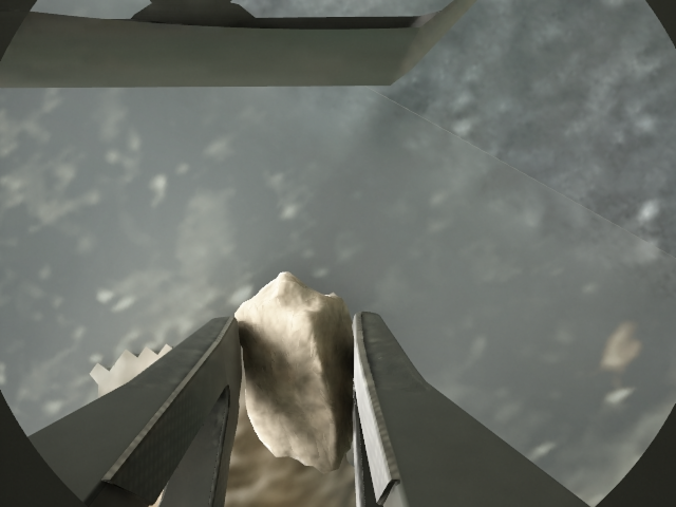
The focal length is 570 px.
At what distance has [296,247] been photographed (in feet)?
0.50

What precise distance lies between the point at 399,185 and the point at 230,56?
0.434 ft

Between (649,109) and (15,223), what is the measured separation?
0.567 feet

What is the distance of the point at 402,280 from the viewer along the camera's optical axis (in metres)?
0.15

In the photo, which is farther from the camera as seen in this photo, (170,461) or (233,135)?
(233,135)

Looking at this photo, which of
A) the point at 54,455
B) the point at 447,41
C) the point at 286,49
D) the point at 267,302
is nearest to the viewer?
the point at 286,49

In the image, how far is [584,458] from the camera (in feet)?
0.53

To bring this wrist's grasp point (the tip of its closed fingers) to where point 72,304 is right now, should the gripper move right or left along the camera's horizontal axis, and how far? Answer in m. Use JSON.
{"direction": "left", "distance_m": 0.065}

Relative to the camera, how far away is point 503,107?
14.9cm

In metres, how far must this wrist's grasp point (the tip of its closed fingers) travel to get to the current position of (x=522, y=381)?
0.07

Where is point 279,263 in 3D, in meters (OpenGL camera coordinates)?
(-0.016, -0.003, -0.153)

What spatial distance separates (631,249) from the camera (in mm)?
154

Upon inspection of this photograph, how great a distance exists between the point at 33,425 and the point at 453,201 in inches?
5.23

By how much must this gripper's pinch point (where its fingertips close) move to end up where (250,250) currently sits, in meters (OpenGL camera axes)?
(-0.015, 0.018, -0.035)

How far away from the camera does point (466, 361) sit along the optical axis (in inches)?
6.17

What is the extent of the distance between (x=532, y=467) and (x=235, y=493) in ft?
0.36

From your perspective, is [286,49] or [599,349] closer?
[286,49]

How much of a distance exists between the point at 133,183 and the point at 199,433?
0.255 ft

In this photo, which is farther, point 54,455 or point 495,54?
point 495,54

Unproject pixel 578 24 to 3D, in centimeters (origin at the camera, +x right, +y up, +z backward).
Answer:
(6.2, 5.9, -14.6)

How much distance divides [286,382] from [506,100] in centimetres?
9.3

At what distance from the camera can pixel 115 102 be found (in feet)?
0.49

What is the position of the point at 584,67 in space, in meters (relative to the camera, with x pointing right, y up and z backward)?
(0.064, 0.048, -0.148)

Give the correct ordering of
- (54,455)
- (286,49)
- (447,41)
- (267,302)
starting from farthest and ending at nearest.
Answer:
(447,41)
(267,302)
(54,455)
(286,49)

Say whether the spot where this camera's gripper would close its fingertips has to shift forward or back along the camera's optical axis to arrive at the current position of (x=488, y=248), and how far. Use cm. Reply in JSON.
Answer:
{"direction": "forward", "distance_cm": 3.5}

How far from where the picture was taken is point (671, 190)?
15.2cm

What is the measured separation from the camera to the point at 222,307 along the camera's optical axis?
0.15 meters
